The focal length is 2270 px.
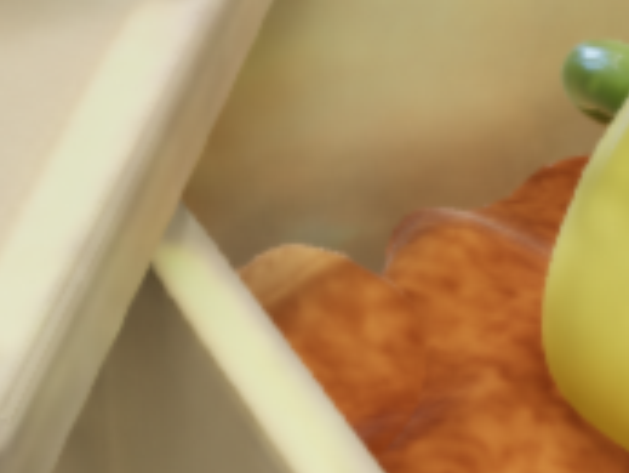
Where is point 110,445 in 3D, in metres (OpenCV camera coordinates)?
(-0.017, 0.018, 0.191)

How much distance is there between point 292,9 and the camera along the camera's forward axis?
8.55 inches

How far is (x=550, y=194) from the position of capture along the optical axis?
0.238 metres

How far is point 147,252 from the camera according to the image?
162 mm

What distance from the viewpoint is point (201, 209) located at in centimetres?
22.6

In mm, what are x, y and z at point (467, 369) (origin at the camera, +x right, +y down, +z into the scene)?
(14, 12, 205)

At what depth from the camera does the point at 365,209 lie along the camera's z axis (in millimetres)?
235

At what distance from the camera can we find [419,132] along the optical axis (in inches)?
9.17

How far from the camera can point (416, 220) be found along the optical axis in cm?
23.1

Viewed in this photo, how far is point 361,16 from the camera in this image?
0.726 feet

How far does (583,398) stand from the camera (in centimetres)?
19.2
